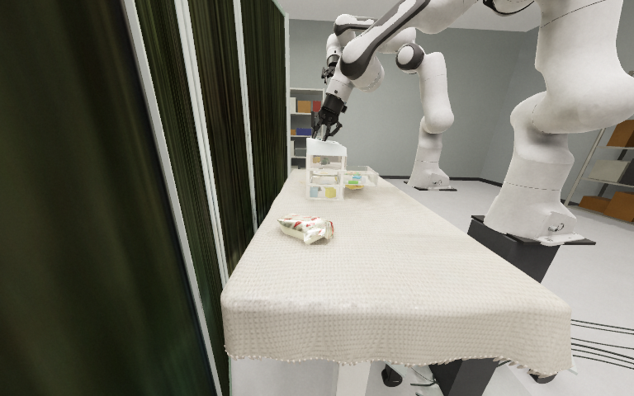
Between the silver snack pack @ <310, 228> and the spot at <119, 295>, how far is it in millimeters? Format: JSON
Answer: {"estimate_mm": 329}
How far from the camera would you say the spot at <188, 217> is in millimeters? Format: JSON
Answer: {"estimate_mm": 426}
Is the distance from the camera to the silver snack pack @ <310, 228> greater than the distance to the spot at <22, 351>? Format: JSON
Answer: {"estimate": true}
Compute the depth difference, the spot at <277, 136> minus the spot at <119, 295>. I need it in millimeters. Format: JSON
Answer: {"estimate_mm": 1343}
